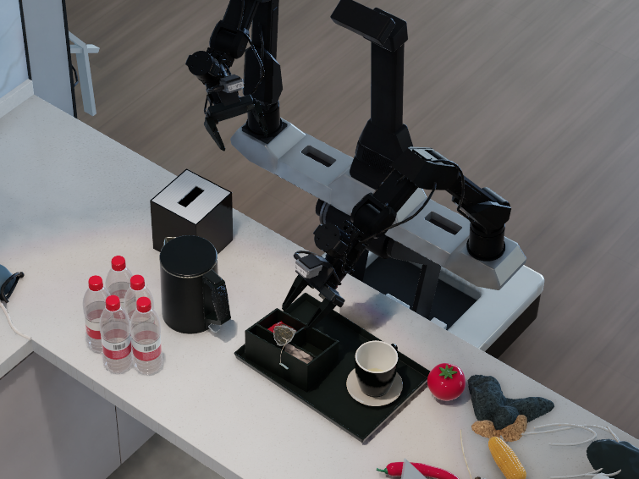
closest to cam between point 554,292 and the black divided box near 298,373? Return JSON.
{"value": "black divided box near 298,373"}

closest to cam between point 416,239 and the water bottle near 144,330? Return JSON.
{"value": "water bottle near 144,330"}

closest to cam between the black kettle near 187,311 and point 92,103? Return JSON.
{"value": "black kettle near 187,311"}

